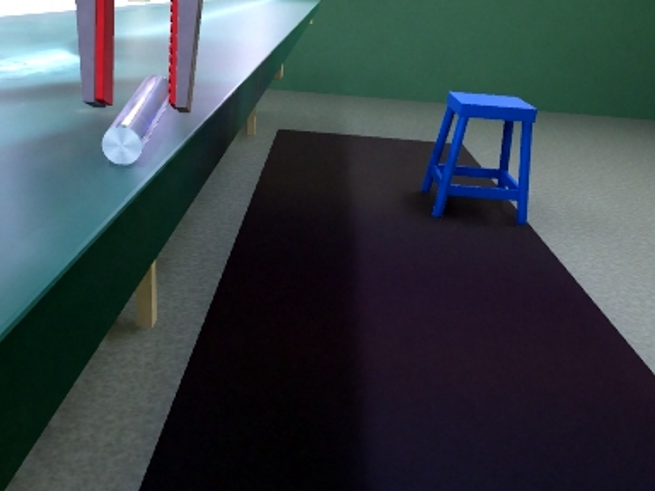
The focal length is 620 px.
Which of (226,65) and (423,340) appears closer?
(226,65)

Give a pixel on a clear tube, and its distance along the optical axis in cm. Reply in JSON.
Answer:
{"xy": [130, 145], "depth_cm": 21.1}

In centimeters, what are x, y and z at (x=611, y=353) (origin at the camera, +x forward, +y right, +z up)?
(160.2, 71.3, -27.3)

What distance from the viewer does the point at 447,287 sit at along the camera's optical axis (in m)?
1.871

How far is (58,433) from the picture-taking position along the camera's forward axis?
1.128m

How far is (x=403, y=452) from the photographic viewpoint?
1.179m

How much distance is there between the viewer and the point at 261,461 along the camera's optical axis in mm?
1116

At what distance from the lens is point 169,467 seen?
1.076 metres

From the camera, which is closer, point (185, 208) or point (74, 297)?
point (74, 297)

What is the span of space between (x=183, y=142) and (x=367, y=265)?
5.678ft

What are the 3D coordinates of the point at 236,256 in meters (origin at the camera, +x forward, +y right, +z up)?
(1.932, -0.288, -0.035)

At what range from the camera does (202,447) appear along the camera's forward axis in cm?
113.2

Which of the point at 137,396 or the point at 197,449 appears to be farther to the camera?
the point at 137,396

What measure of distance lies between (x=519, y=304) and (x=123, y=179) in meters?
1.738

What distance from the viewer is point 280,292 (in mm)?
1736

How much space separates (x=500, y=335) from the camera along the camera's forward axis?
1.635m

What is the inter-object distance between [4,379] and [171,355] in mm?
1343

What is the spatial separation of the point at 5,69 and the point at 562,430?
4.063 feet
